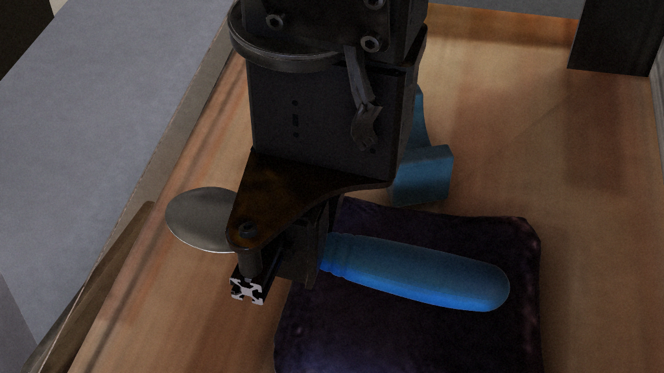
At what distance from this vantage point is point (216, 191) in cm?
29.9

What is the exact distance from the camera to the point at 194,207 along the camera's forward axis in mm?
295

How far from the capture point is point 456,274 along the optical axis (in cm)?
26.9

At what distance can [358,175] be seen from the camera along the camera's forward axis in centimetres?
23.1

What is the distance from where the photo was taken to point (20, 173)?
46.42 inches

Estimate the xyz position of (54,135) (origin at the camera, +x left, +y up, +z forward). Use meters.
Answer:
(0.463, 0.086, 1.243)

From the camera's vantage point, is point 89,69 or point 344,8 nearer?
point 344,8

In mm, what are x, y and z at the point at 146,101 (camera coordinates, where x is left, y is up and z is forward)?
(325, 148, 1304)

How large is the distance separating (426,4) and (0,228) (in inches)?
40.76

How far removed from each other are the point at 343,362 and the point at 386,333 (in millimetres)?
21

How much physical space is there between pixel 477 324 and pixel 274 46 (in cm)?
15.6

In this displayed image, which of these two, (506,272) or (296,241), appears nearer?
(296,241)

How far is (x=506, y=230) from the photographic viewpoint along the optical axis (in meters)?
0.337

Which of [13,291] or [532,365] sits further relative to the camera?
[13,291]

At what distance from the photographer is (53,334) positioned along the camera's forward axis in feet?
1.093

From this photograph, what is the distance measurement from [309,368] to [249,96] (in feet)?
0.394

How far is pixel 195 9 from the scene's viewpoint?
1511mm
